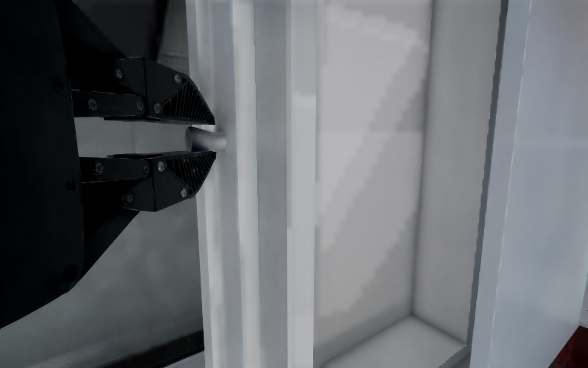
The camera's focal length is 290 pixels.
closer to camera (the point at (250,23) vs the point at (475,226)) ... The point at (250,23)
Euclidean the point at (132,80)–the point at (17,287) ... 8.2 centimeters
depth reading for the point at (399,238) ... 40.1 centimeters
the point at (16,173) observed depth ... 6.0 centimeters
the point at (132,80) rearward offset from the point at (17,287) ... 5.3 centimeters
